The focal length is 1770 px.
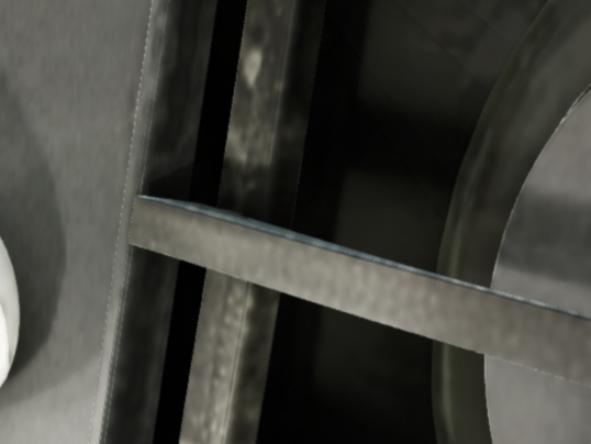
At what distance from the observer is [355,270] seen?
11.70 inches

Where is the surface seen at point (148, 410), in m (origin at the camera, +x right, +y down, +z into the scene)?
(-0.030, 0.038, 0.361)

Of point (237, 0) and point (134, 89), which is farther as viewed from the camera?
point (237, 0)

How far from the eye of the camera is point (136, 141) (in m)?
0.350

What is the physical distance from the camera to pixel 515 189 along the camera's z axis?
0.331 m

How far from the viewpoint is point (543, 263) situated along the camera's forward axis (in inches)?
12.03

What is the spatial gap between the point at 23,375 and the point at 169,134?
0.067 metres

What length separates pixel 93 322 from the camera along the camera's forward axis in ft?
1.191

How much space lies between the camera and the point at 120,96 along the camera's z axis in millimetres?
360

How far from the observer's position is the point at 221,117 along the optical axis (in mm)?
409

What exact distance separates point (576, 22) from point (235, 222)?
2.82 inches

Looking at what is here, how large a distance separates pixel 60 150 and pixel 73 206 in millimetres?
13

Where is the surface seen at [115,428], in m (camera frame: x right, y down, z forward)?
(-0.036, 0.041, 0.356)

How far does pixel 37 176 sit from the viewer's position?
1.251 feet

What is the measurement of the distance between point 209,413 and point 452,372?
0.164 feet

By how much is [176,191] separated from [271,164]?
0.022 m

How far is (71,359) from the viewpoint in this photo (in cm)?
36.8

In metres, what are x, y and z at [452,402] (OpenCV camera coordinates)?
(0.030, 0.035, 0.342)
